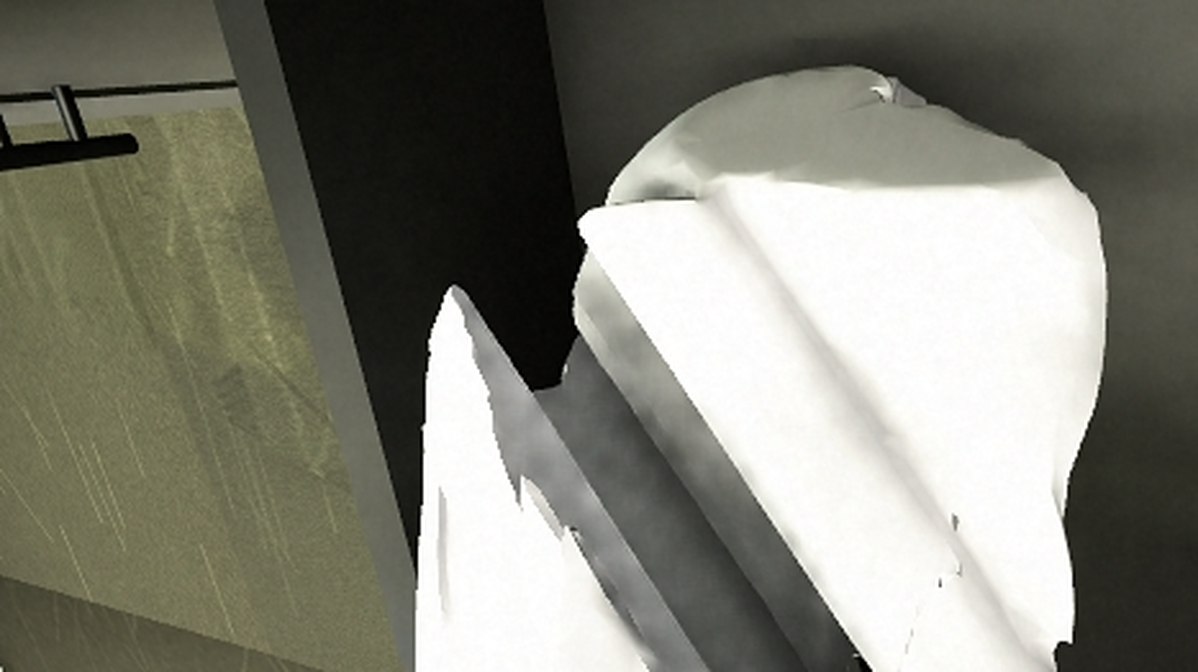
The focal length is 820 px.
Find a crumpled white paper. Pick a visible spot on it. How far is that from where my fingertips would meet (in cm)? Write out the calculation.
Where the fingertips would meet: at (672, 664), depth ~ 11.7 cm
Crumpled white paper: at (758, 368), depth ~ 9.2 cm
Ahead = object depth - fingertip depth = 9.2 - 11.7 = -2.5 cm
Right of the fingertips ~ 0.9 cm
Down from the fingertips ~ -4.2 cm
Distance = sqrt(ahead**2 + right**2 + down**2) = sqrt((-2.5)**2 + 0.9**2 + (-4.2)**2) = 5.0 cm
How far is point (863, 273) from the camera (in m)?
0.095
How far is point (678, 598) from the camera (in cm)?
13.3
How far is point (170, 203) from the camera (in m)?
1.397
